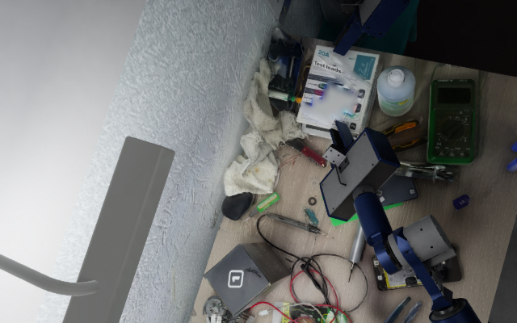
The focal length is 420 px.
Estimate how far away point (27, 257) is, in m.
0.49
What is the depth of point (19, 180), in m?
0.45
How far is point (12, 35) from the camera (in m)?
0.40
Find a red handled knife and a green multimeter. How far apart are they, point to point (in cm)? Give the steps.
Red handled knife: at (315, 158), depth ≈ 93.7 cm
Green multimeter: at (444, 126), depth ≈ 85.5 cm
Difference across the image ≈ 25.8 cm
Depth difference = 93.7 − 85.5 = 8.2 cm
Total distance = √(difference across the image² + depth difference²) = √(25.8² + 8.2²) = 27.1 cm
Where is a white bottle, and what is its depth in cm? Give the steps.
Pixel: (404, 94)
Edge pixels: (377, 90), (414, 90)
Span in the image = 414 − 377 = 37 px
True span ≈ 6.7 cm
Depth = focal length × true span / span in the image = 420 × 6.7 / 37 = 76.1 cm
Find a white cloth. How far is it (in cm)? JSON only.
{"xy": [262, 177], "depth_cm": 95.4}
